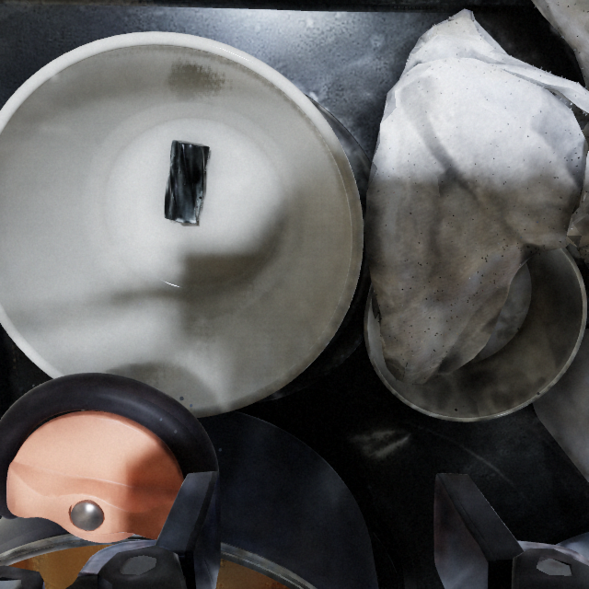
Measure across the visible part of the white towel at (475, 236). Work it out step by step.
Physical size ≈ 16.3 cm
Edges: (475, 20), (475, 356)
Size in pixels = 356 - 20 = 336 px
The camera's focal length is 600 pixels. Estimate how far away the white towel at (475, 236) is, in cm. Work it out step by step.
Depth = focal length * physical size / size in pixels = 600 * 16.3 / 336 = 29.1 cm
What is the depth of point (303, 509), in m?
0.286
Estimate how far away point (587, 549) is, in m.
0.354
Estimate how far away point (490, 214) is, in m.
0.271
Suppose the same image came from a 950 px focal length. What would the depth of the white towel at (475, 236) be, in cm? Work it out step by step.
Depth = focal length * physical size / size in pixels = 950 * 16.3 / 336 = 46.1 cm
